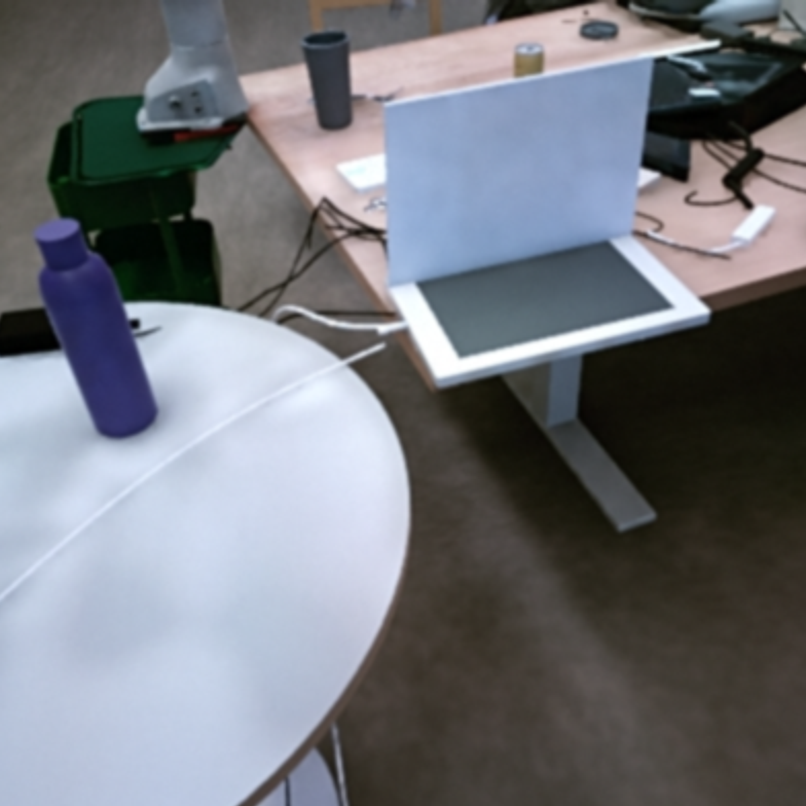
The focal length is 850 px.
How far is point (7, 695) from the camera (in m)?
0.731
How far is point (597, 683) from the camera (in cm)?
151.4
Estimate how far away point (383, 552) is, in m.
0.821
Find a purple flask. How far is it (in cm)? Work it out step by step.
Position in the image: (89, 297)
Edge pixels: (51, 221), (136, 433)
Apparent size = √((136 - 51)² + (433 - 221)²) = 228 px
Physical size ≈ 25.1 cm
Distance = focal length × physical size / apparent size = 850 × 25.1 / 228 = 93.6 cm
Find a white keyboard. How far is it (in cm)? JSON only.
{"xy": [371, 177], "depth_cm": 142.3}
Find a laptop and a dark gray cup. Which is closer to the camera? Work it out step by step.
Laptop: at (527, 175), depth ≈ 112.4 cm
Dark gray cup: at (334, 44), depth ≈ 156.8 cm
Compare the depths: 112.4 < 156.8
Answer: laptop
